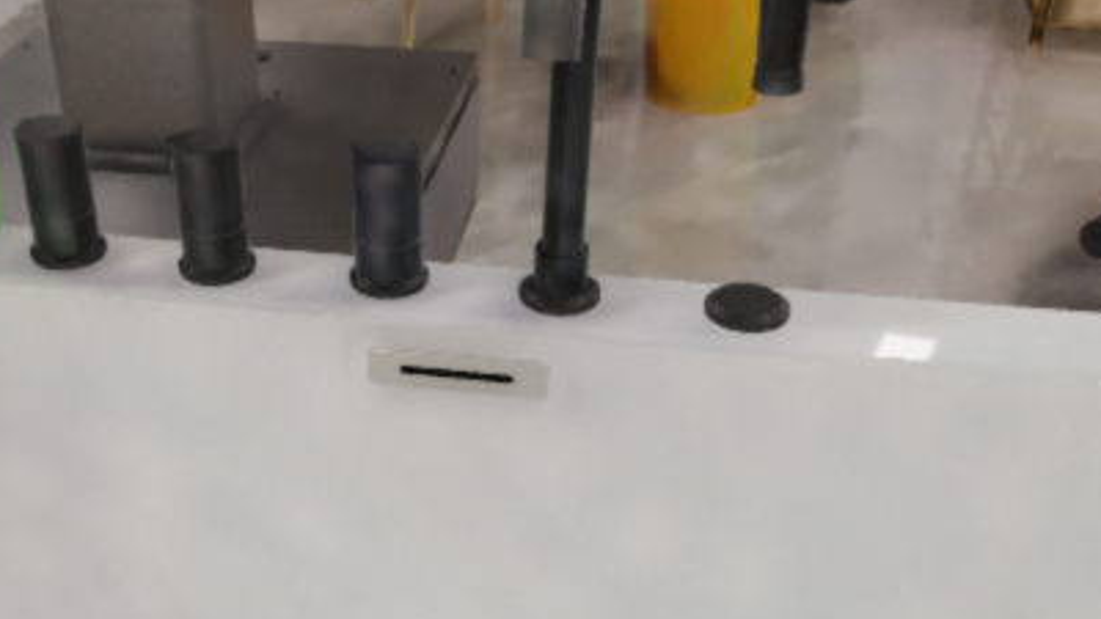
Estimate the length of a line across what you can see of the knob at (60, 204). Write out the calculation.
True size ~ 8.1 cm
Edges: (45, 116), (70, 255)
Size in the image = sqrt((70 - 45)**2 + (255 - 116)**2) = 141 px
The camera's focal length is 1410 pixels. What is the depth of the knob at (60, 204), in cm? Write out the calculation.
Distance = focal length * true size / size in the image = 1410 * 8.1 / 141 = 81.0 cm
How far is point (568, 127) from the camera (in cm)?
72.2
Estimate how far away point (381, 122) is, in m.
1.353
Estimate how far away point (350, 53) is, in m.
1.508
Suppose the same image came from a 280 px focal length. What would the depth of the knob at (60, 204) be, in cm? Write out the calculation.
Distance = focal length * true size / size in the image = 280 * 8.1 / 141 = 16.1 cm
